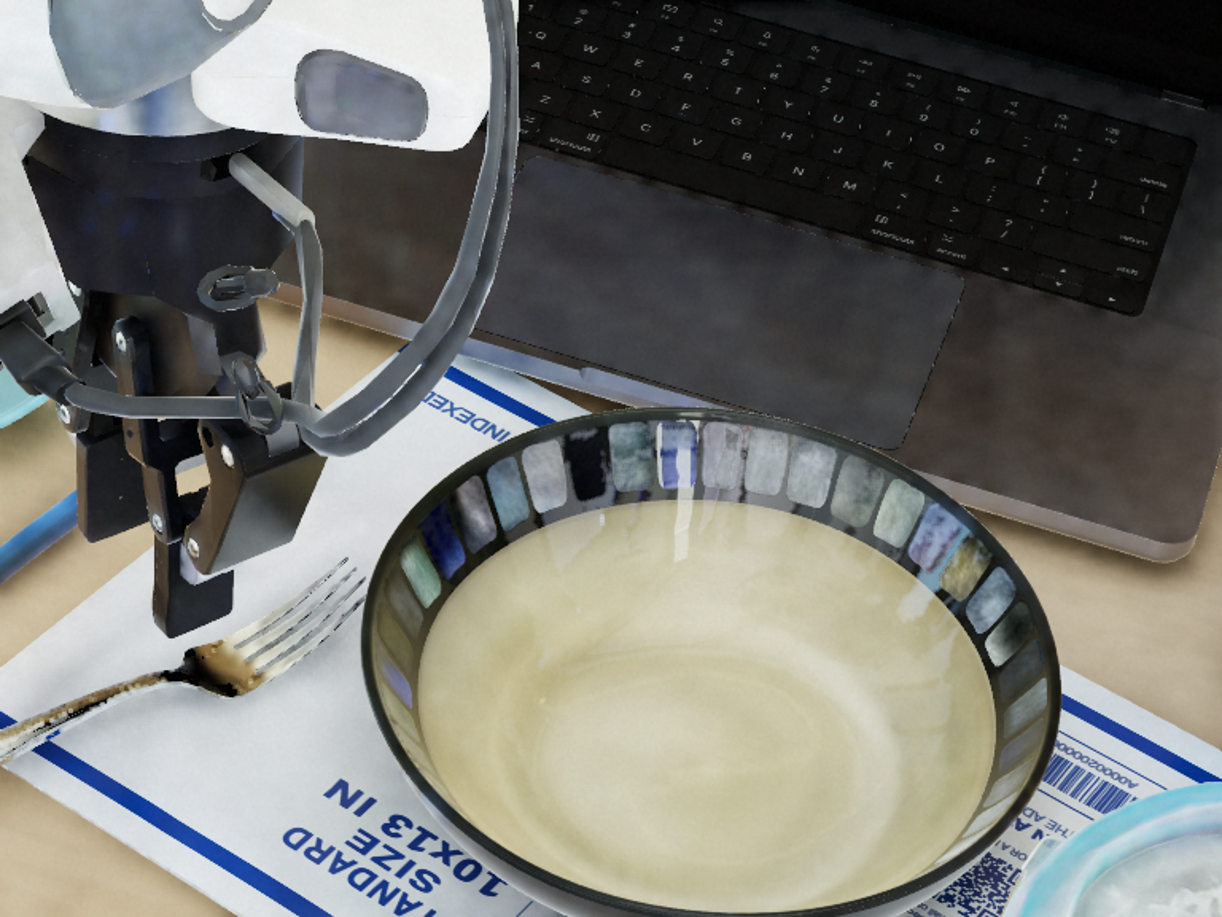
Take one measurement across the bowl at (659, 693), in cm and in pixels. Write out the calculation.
True size ~ 19.8 cm
Opposite edges: (361, 661), (1059, 661)
Size in pixels = 1059 - 361 = 698 px
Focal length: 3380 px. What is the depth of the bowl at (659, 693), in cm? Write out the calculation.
Depth = focal length * true size / size in pixels = 3380 * 19.8 / 698 = 95.9 cm
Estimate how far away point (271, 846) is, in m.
0.955
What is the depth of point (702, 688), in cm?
100.9
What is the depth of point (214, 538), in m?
0.871
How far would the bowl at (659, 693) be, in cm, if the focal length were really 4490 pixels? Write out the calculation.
Depth = focal length * true size / size in pixels = 4490 * 19.8 / 698 = 127.4 cm
